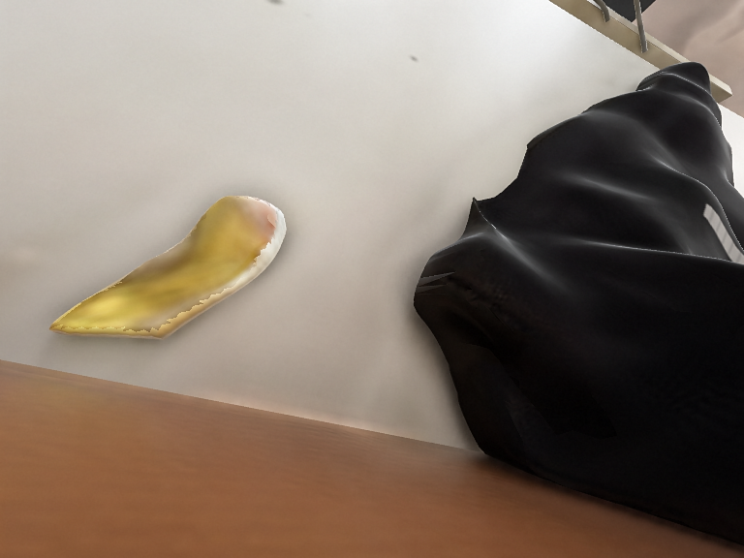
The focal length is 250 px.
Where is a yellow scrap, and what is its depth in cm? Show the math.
Position in the image: (250, 228)
Endpoints: (155, 256), (198, 315)
Size in the image = sqrt((198 - 155)^2 + (315 - 256)^2) = 73 px
Real size ≈ 1.8 cm
Distance from the camera = focal length * real size / size in the image = 250 * 1.8 / 73 = 6.2 cm
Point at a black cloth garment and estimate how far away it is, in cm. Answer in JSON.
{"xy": [627, 193], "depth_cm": 9.7}
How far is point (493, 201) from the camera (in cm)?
10.6
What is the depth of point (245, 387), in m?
0.064
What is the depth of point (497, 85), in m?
0.130
